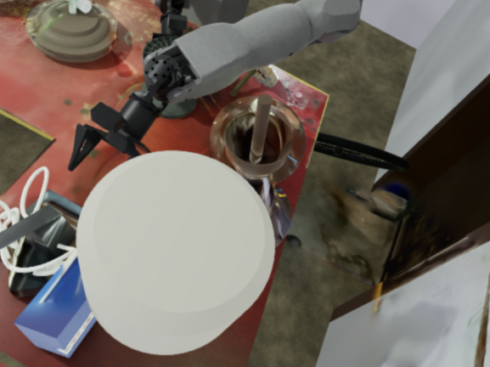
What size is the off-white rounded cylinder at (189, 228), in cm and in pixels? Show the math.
Actual span ≈ 25.3 cm
Endpoints: (97, 321), (241, 176)
Span in the image = √((241 − 97)² + (321 − 176)²) = 204 px
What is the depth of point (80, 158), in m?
0.69
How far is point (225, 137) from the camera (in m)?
0.66
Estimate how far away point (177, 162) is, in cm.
53.4
